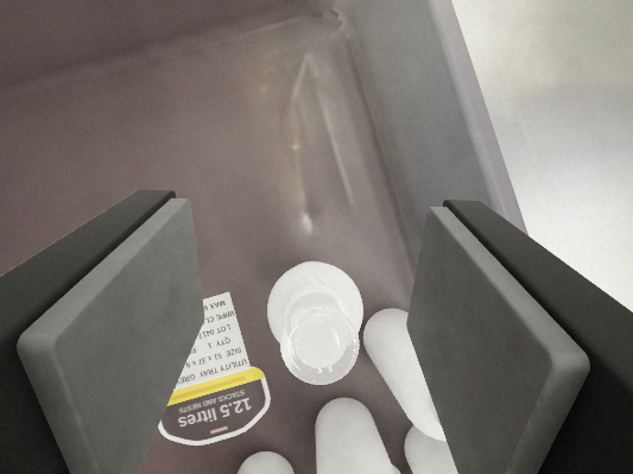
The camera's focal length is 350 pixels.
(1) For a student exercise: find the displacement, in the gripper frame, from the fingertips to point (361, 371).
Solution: Right by 34 millimetres, down by 150 millimetres, forward by 116 millimetres.
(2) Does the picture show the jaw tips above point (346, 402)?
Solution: Yes.
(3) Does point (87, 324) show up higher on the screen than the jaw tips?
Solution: No.
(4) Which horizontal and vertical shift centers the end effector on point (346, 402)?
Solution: Right by 23 millimetres, down by 159 millimetres.
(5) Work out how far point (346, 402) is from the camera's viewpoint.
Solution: 225 millimetres.
